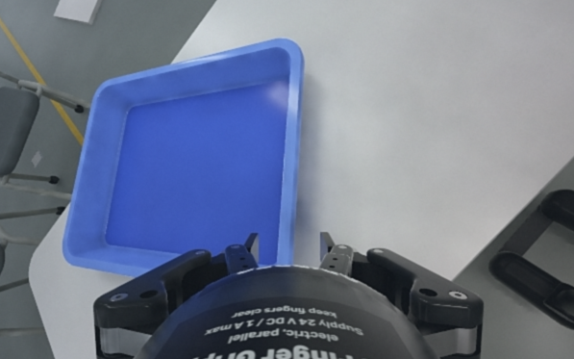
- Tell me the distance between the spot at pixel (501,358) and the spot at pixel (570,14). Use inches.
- Estimated: 37.8 inches.
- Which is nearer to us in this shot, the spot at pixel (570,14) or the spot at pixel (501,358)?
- The spot at pixel (570,14) is closest.
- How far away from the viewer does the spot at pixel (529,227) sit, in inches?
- Around 28.5 inches.
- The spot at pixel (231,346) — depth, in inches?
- Its depth is about 1.2 inches.
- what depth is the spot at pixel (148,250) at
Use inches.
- Close to 14.3 inches.
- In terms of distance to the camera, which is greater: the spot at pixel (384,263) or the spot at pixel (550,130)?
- The spot at pixel (550,130) is further.
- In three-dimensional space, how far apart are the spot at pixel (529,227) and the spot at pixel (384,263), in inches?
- 35.6 inches
